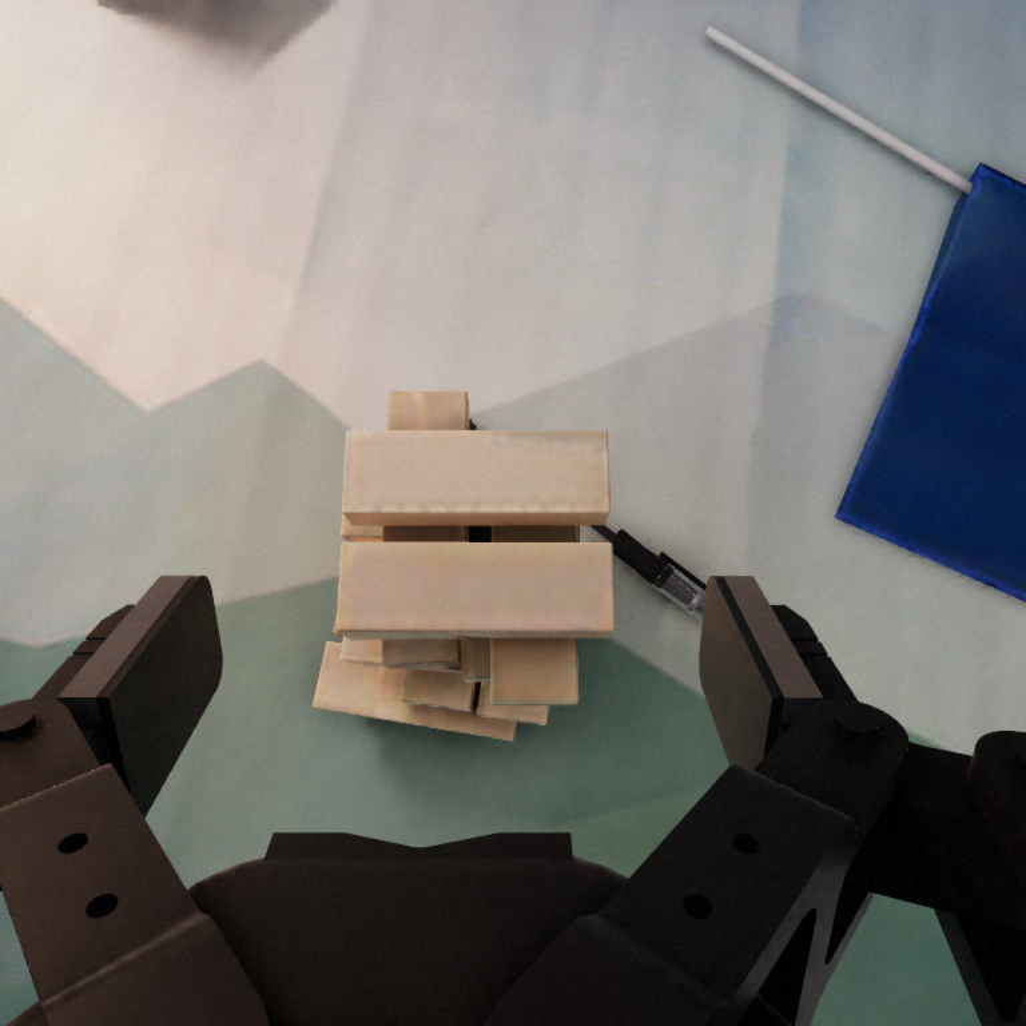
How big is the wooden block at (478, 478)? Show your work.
True size ≈ 7.5 cm
Edge pixels: (343, 478), (608, 478)
Apparent size = 608 − 343 = 265 px
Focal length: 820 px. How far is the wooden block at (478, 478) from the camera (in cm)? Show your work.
Depth = focal length × true size ÷ apparent size = 820 × 7.5 ÷ 265 = 23.2 cm
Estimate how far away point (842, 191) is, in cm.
39.4
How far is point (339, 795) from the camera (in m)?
0.32
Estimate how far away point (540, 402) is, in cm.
36.5
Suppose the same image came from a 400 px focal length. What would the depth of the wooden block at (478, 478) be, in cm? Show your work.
Depth = focal length × true size ÷ apparent size = 400 × 7.5 ÷ 265 = 11.3 cm
